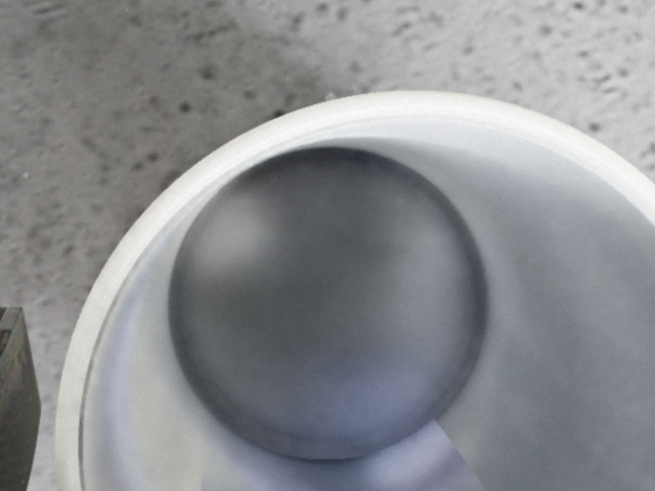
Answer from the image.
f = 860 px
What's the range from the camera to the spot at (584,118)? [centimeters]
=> 19.7 cm, roughly.
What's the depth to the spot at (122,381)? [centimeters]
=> The depth is 12.3 cm.
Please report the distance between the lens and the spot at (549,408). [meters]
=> The camera is 0.154 m from the spot at (549,408).
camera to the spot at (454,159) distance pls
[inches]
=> Looks like 5.6 in.
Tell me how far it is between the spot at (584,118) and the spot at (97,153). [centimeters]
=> That's roughly 10.9 cm.
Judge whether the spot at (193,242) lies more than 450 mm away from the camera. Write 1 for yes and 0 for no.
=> 0
